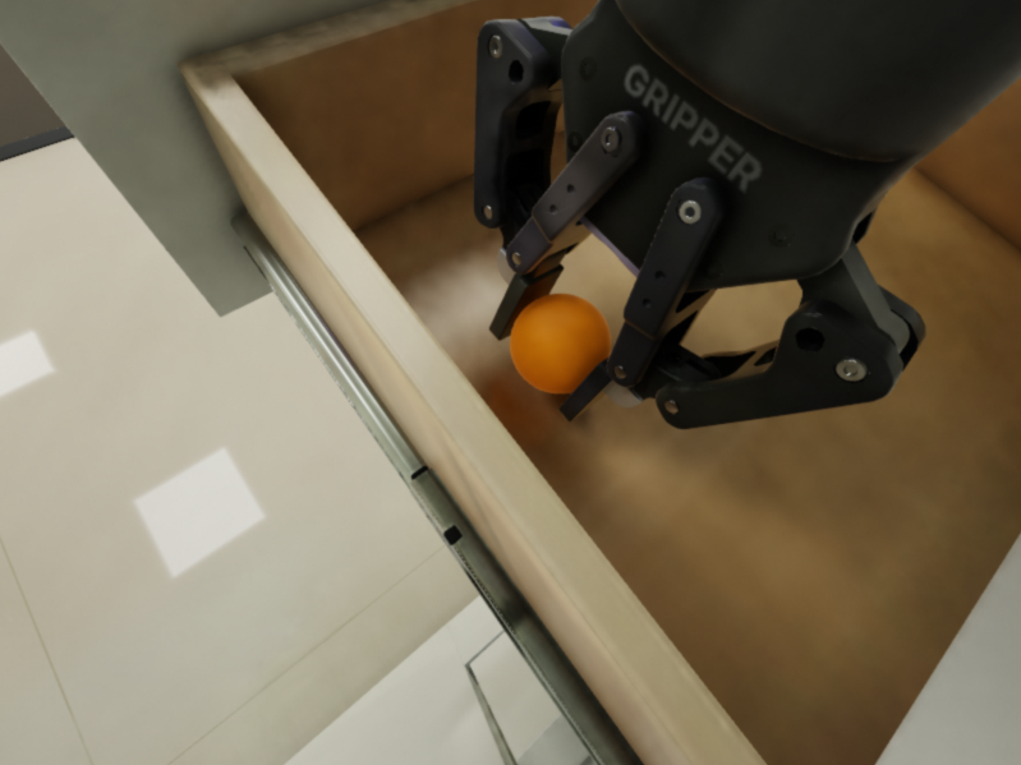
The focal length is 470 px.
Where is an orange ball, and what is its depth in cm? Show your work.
Location: (553, 342)
Opposite edges: (522, 376), (594, 305)
Size in the image = √((594 - 522)² + (376 - 305)²) = 101 px
True size ≈ 3.8 cm
Distance from the camera = focal length · true size / size in the image = 470 · 3.8 / 101 = 17.7 cm
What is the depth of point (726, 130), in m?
0.098
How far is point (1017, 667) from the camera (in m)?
0.060
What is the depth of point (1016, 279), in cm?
28.5
